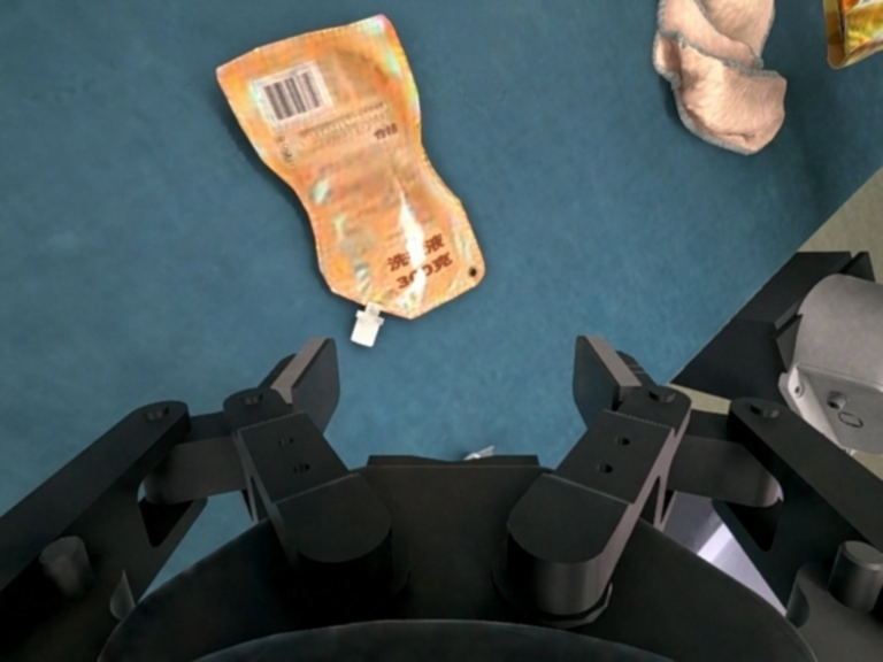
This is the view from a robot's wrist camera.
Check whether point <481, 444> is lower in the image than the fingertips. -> Yes.
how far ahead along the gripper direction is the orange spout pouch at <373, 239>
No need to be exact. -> It's 16 centimeters.
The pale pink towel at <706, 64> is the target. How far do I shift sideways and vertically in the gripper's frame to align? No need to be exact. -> Go 19 centimeters right and 13 centimeters up.
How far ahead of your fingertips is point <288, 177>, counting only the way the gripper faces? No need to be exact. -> Point <288, 177>: 16 centimeters.
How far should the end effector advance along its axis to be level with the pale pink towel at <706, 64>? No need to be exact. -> Still 29 centimeters.
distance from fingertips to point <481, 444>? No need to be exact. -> Close to 25 centimeters.
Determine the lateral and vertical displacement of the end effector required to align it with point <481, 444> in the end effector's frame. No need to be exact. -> Move the gripper 2 centimeters right and 15 centimeters down.
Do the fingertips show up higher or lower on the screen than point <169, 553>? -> The fingertips are higher in the image.
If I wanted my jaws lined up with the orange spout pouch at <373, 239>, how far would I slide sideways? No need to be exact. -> 5 centimeters left, roughly.
